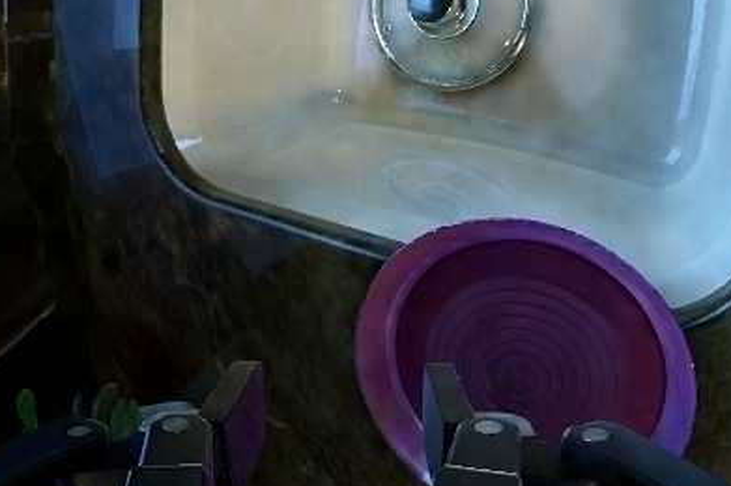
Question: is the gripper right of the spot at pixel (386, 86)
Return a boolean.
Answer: False

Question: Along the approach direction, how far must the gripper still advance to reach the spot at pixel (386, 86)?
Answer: ~15.3in.

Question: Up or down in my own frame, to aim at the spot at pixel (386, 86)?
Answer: Up.

